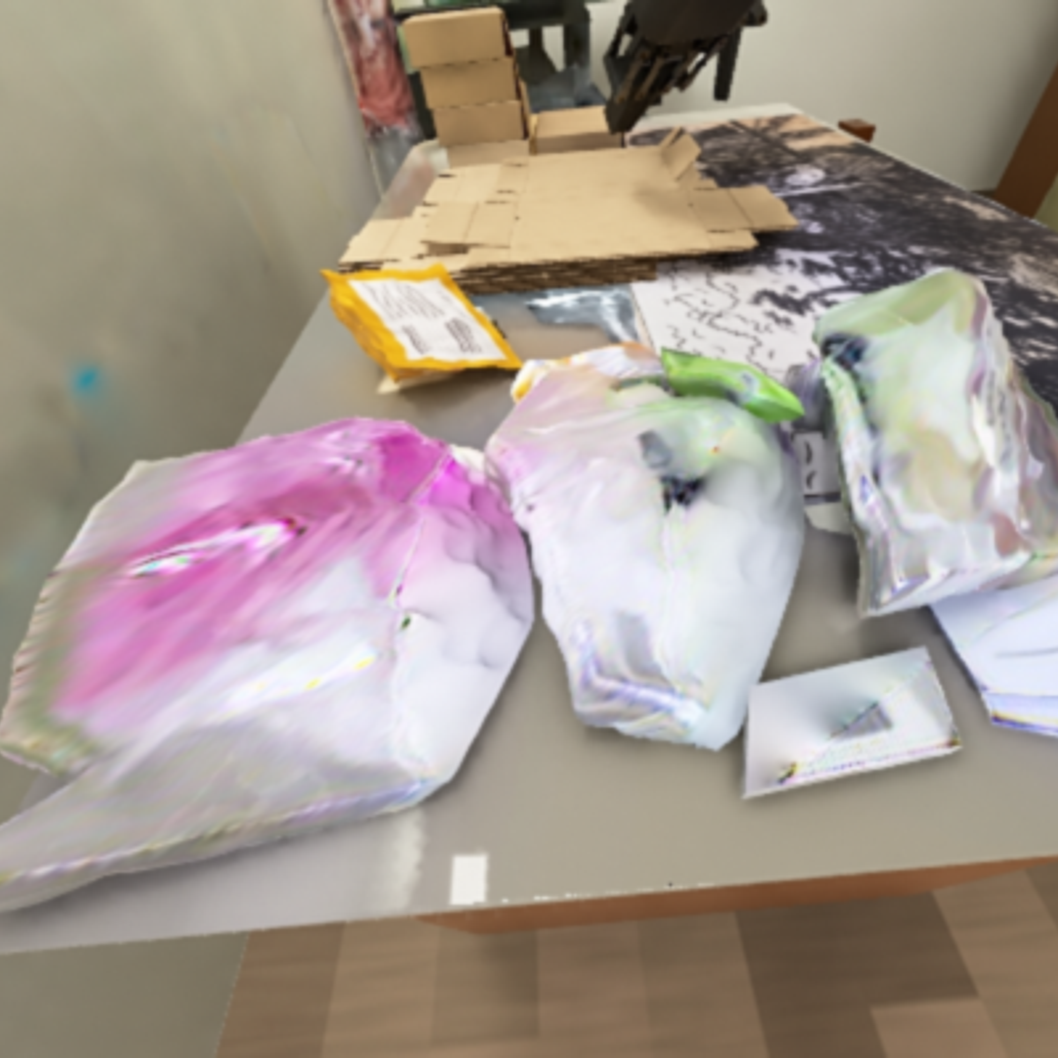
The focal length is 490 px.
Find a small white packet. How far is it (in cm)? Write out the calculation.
Position in the image: (786, 739)
Opposite edges: (743, 742), (944, 698)
Span in pixels = √((944 − 743)² + (742 − 698)²) = 206 px
Physical span ≈ 7.7 cm
Distance = focal length × physical span ÷ span in pixels = 490 × 7.7 ÷ 206 = 18.3 cm
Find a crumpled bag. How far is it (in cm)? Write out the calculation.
Position in the image: (950, 488)
Opposite edges: (915, 278), (1021, 586)
Span in pixels = √((1021 − 915)² + (586 − 278)²) = 326 px
Physical span ≈ 14.3 cm
Distance = focal length × physical span ÷ span in pixels = 490 × 14.3 ÷ 326 = 21.5 cm
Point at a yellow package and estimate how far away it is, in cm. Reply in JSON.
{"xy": [429, 326], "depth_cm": 33.2}
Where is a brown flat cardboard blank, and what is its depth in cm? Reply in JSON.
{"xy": [591, 183], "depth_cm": 57.0}
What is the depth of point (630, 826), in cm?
16.9
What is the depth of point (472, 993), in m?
0.677
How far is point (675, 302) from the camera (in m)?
0.417
